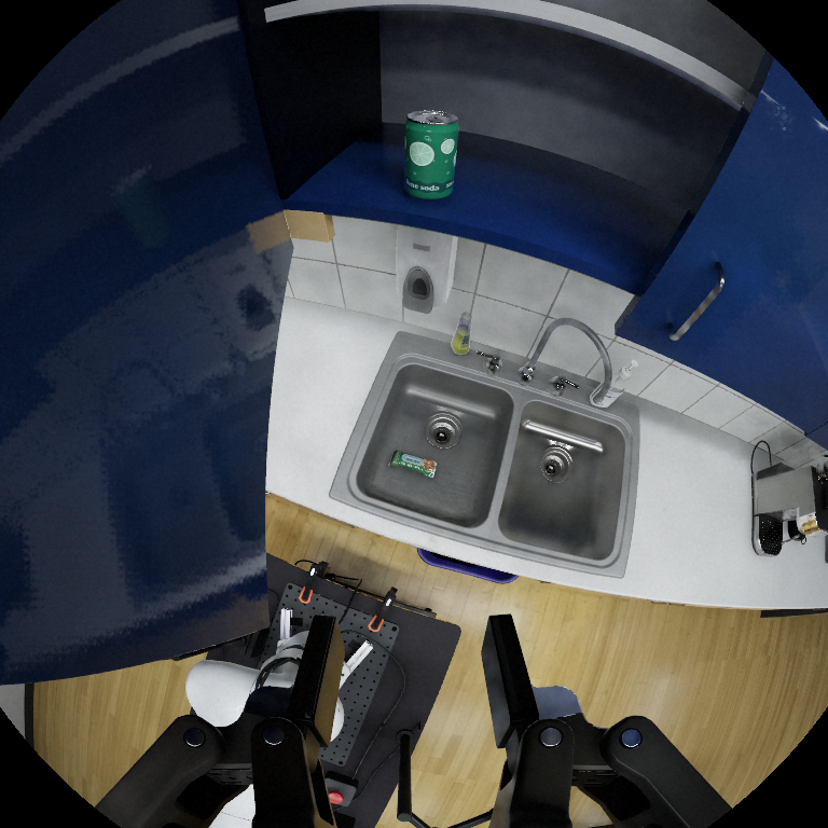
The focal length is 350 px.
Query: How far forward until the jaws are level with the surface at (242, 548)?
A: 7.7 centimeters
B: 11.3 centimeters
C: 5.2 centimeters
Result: B
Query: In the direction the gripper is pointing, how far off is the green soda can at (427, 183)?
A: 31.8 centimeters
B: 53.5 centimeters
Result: A
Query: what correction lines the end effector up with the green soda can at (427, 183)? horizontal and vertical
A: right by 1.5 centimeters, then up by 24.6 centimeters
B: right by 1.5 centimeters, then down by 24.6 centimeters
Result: A
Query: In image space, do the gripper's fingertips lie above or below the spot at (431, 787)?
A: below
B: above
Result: B
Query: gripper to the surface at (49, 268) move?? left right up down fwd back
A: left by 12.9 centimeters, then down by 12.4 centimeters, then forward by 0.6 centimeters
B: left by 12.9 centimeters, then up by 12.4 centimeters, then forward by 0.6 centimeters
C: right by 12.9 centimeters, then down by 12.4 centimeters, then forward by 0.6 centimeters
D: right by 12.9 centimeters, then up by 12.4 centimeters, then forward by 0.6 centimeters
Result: B
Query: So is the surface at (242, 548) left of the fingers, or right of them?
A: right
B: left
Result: B
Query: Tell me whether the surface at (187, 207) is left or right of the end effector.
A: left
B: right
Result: A
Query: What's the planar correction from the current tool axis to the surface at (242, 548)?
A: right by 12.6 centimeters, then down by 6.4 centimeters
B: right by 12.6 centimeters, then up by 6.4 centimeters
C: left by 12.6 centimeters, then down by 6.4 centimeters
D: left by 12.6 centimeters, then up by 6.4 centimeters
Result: C
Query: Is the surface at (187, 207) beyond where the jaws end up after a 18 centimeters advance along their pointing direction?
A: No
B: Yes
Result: A
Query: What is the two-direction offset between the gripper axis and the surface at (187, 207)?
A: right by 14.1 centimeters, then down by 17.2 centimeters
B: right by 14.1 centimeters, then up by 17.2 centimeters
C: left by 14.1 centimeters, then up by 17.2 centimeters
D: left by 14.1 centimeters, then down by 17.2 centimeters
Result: C
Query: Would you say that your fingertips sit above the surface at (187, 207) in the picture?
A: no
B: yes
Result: A
